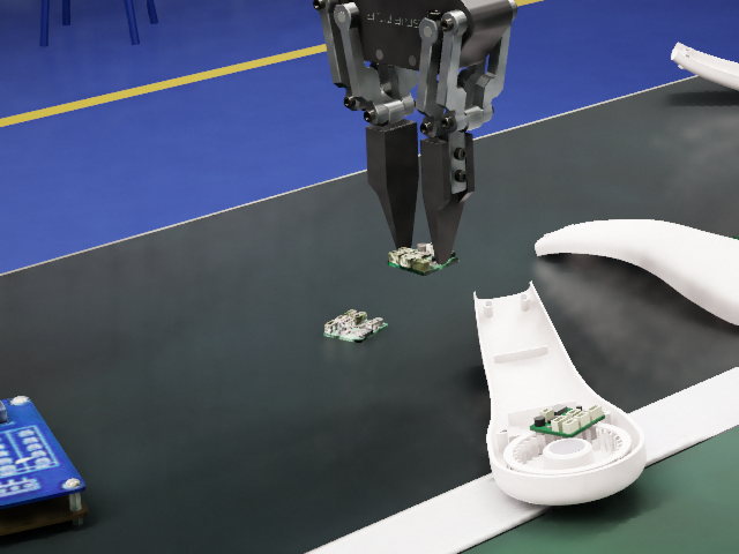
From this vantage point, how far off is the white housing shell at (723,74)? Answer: 129.6 cm
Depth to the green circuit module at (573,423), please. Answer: 77.3 cm
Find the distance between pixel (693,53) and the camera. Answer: 132.7 cm
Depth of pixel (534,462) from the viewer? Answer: 78.0 cm
